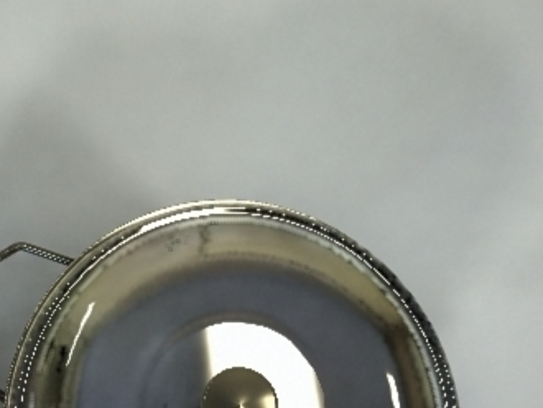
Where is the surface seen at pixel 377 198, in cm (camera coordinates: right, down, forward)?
(3.5, -0.2, 25.7)

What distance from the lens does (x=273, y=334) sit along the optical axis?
0.16 metres

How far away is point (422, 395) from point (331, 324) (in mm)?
23

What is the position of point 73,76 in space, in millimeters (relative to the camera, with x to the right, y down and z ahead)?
(-69, -45, 262)

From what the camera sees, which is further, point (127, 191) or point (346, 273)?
point (127, 191)

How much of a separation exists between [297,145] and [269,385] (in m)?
0.13

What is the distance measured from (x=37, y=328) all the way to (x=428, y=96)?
16.6cm

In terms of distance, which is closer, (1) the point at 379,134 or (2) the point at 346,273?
(2) the point at 346,273

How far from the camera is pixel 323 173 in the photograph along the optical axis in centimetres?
25.8

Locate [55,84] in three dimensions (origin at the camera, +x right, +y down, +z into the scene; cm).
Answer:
(-7.5, -4.2, 26.0)

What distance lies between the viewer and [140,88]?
0.26 metres

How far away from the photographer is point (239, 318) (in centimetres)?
16.0

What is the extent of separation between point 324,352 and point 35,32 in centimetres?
17.1

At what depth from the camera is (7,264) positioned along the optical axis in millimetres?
236

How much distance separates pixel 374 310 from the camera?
16.6 cm

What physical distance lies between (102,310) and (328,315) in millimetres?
47

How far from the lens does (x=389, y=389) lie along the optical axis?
159 mm

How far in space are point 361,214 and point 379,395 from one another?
103mm

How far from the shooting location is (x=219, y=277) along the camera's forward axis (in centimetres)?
16.3

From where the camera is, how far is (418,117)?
0.884 ft
